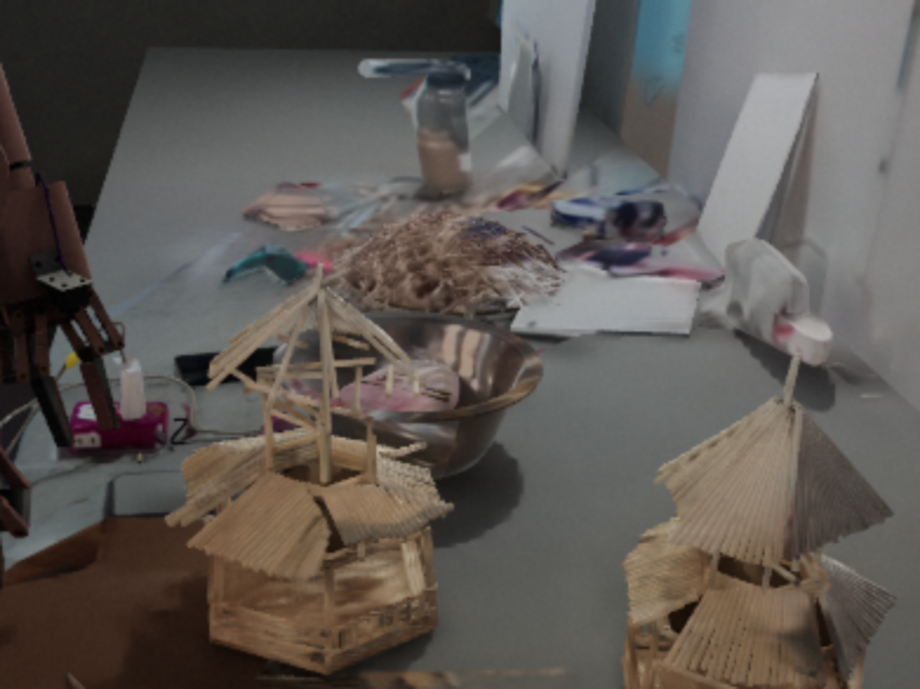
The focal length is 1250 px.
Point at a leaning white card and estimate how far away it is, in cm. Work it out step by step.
Position in the image: (735, 184)
Edges: (717, 258), (787, 73)
Size in pixels = sqrt((787 - 717)^2 + (258 - 73)^2) = 198 px
True size ≈ 28.9 cm
Depth = focal length * true size / size in pixels = 1250 * 28.9 / 198 = 182.4 cm
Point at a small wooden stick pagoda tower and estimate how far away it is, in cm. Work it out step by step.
Position in the image: (749, 603)
Edges: (642, 535), (894, 604)
Size in pixels = sqrt((894 - 642)^2 + (604 - 535)^2) = 261 px
True size ≈ 18.9 cm
Depth = focal length * true size / size in pixels = 1250 * 18.9 / 261 = 90.5 cm
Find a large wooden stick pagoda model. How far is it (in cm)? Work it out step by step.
Position in the image: (347, 596)
Edges: (247, 326), (370, 655)
Size in pixels = sqrt((370 - 247)^2 + (655 - 326)^2) = 351 px
True size ≈ 27.3 cm
Depth = focal length * true size / size in pixels = 1250 * 27.3 / 351 = 97.2 cm
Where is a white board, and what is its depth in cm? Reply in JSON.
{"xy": [582, 309], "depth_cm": 168.0}
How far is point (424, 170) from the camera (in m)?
2.176
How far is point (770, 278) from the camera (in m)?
1.532
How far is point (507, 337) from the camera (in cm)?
133.3
